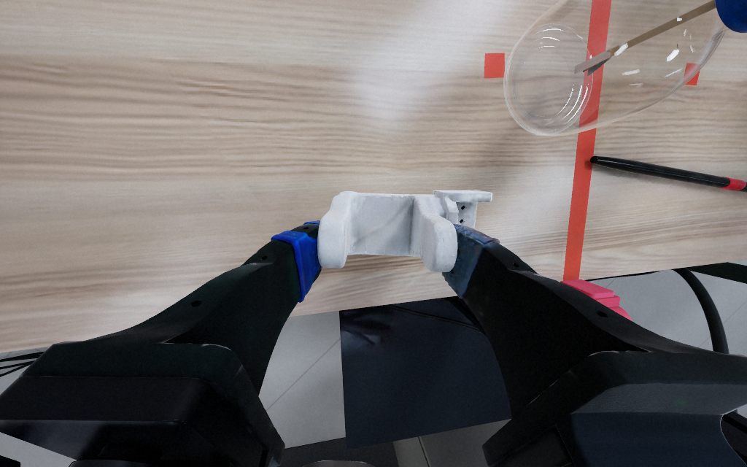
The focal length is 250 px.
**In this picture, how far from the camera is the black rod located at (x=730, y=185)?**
Approx. 10.5 inches.

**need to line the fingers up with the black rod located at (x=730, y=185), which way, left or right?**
Right.

